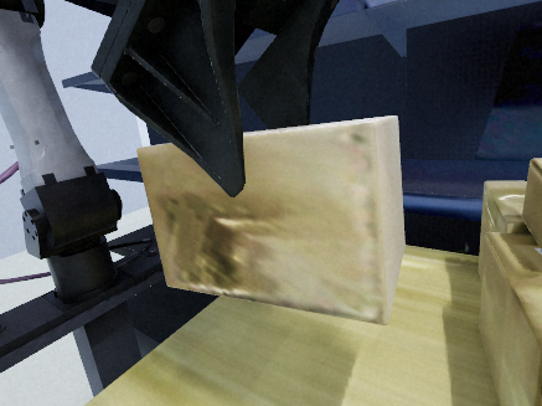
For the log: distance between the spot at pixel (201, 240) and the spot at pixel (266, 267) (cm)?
approx. 4.3 centimetres
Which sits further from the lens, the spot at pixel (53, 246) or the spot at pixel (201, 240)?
the spot at pixel (53, 246)
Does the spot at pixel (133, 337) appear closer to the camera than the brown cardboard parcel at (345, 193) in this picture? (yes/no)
no
